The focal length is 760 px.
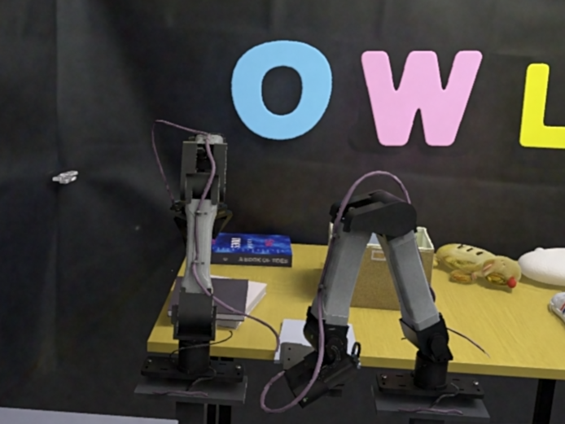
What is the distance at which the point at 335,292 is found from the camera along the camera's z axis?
134.1cm

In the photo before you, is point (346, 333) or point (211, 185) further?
point (211, 185)

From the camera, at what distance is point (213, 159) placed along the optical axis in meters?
1.554

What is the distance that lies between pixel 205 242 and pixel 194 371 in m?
0.251

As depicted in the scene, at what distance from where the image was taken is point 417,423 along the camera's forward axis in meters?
1.469

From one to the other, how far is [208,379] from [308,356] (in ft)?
0.666

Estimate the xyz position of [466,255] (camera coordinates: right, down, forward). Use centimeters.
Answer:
(52.7, 12.4, 220.8)

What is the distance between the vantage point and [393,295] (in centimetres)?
191.8

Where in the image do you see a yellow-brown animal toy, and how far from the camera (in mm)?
[502,274], 2100 mm

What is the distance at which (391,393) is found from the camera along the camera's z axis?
1.503 metres

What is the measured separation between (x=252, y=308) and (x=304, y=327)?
1.630 feet

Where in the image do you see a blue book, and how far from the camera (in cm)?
[235, 252], 218.9 cm

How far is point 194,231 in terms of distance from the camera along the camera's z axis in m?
1.512

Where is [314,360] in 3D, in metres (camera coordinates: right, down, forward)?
(0.058, 0.269, 1.386)

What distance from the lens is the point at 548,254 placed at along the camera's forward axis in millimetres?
2181

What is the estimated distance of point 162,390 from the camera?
1456 mm

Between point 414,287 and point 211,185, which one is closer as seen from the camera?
point 414,287

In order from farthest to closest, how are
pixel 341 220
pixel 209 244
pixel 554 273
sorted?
pixel 554 273 > pixel 209 244 > pixel 341 220

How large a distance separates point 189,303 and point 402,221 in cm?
44.1
